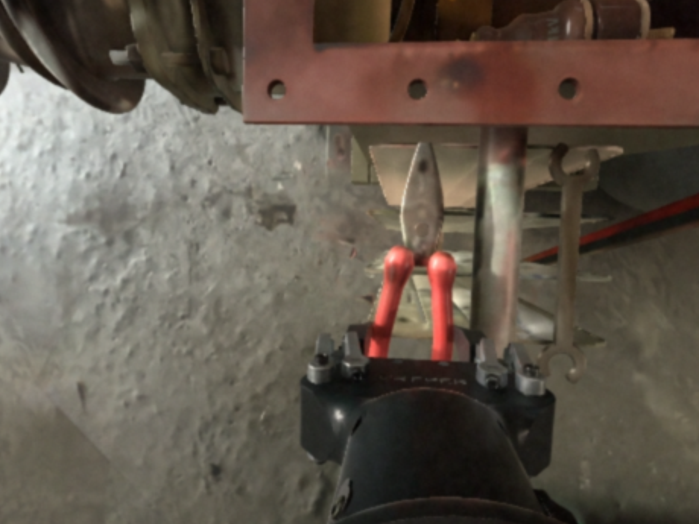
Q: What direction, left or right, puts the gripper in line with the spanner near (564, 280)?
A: right
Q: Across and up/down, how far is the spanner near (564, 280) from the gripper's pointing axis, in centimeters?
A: right 11.6cm; up 3.3cm
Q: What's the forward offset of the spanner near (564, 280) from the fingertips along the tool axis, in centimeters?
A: 1.7cm
